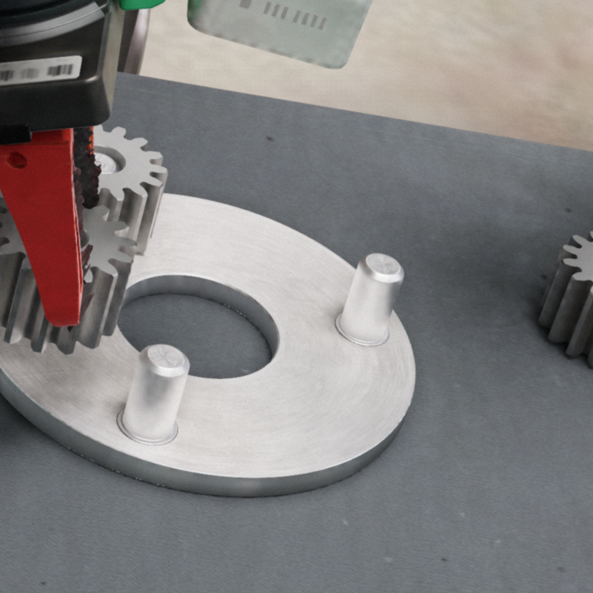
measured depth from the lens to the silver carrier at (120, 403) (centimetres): 69.2
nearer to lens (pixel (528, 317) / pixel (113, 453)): pixel (113, 453)
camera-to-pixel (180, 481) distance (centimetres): 67.8
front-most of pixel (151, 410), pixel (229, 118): pixel (151, 410)
